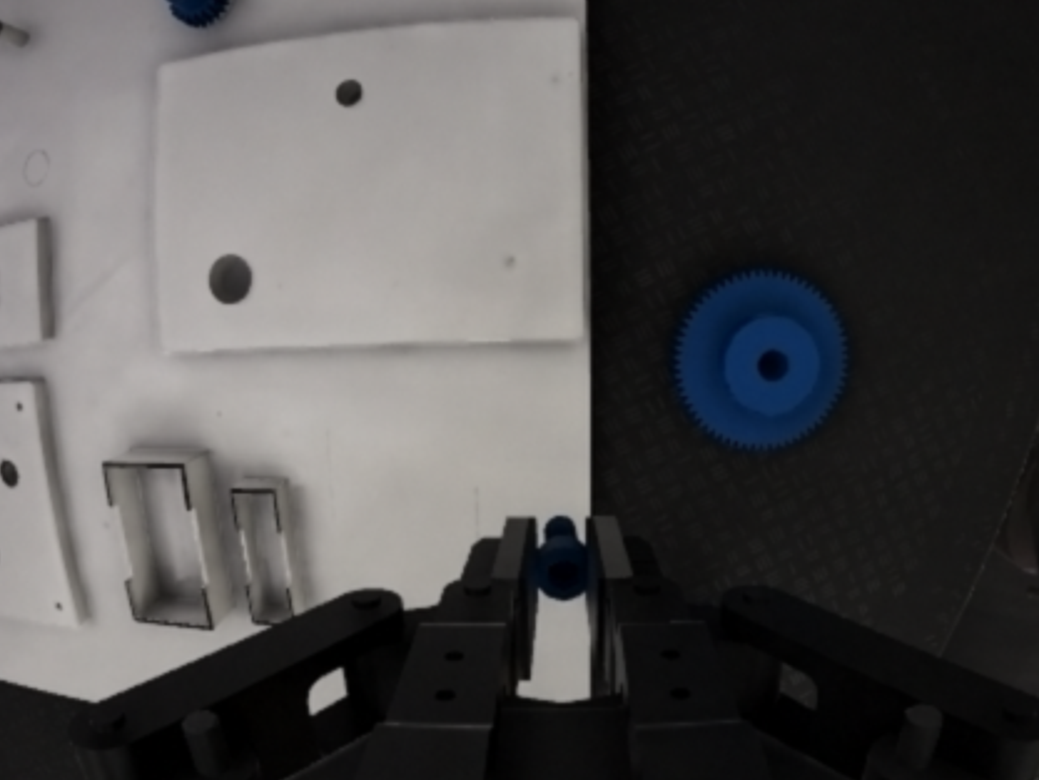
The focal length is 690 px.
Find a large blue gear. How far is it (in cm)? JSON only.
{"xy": [728, 307], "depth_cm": 22.2}
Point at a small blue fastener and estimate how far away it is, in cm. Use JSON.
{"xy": [569, 579], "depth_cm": 15.2}
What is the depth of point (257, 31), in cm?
20.4
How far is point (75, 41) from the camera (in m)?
0.200
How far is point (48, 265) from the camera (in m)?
0.217
